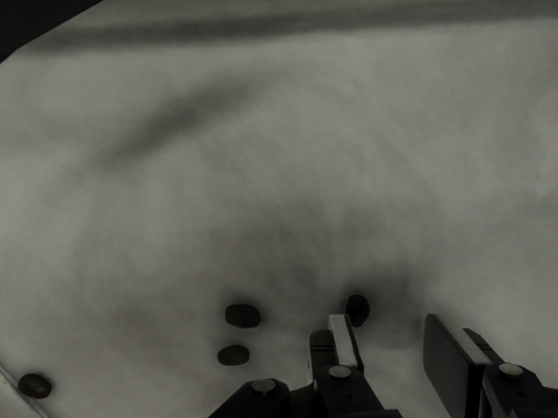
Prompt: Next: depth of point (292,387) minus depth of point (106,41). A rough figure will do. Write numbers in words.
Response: one inch

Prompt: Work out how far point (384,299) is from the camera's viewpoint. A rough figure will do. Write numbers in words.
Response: seven inches

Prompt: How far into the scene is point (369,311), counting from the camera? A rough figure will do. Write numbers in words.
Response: seven inches

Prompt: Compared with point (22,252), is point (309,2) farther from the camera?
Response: no

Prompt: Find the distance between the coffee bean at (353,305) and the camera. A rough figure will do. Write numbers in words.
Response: seven inches

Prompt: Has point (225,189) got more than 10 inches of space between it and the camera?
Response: no

